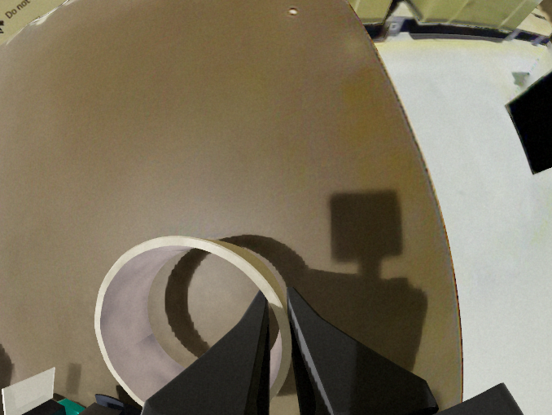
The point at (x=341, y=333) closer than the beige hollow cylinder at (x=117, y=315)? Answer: Yes.
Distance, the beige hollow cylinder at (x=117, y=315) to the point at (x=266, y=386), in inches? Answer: 3.0 inches.
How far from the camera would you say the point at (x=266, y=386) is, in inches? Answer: 3.2 inches.
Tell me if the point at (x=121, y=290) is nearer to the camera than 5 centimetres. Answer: No.
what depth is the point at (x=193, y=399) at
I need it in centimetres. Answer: 3.8 centimetres.
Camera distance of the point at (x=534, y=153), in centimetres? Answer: 90.4 centimetres.
